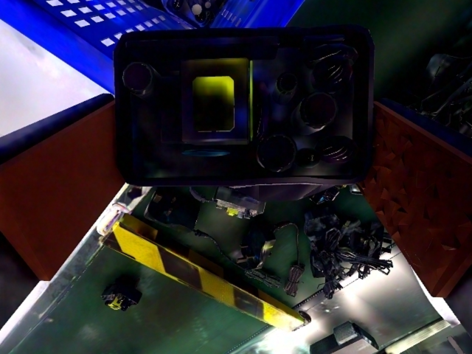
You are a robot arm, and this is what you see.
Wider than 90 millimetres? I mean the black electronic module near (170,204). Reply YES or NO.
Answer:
NO
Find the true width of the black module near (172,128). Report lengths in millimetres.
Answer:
50 millimetres
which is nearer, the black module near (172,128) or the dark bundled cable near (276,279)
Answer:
the black module
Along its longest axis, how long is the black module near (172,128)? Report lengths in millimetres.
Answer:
74 millimetres
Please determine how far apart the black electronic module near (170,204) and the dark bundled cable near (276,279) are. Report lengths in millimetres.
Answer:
256 millimetres
